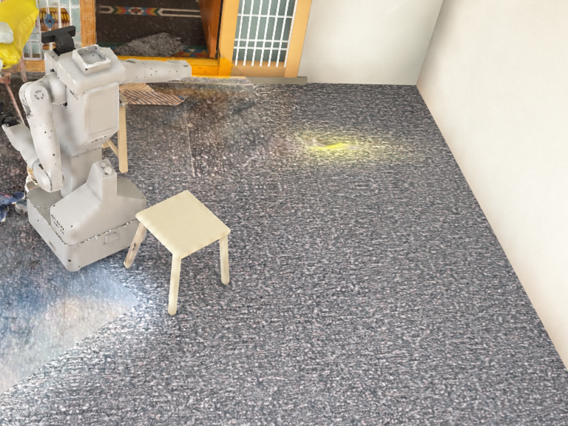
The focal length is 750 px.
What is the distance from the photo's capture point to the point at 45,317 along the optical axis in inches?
150.17

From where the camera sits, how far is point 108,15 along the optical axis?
19.465 feet

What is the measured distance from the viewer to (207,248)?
4.34m

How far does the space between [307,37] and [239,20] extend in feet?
1.69

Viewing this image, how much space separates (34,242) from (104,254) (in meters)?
0.43

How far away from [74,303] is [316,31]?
272.6 centimetres

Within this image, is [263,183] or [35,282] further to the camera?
[263,183]

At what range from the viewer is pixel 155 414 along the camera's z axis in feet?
11.52

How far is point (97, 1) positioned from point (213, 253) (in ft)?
9.35

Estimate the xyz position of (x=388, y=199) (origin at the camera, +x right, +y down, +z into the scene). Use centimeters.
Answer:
(68.7, -9.0, 489.8)

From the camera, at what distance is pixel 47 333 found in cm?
374.5

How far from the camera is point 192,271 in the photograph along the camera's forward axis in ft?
13.74

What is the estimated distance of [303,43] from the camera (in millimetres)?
5505

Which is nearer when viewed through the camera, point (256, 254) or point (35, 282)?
point (35, 282)

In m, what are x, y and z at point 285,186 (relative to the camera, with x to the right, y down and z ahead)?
(0.012, -0.170, 4.834)

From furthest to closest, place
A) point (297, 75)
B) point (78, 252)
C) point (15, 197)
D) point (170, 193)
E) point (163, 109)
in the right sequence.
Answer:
point (297, 75), point (163, 109), point (170, 193), point (15, 197), point (78, 252)

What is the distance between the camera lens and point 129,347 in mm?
3762
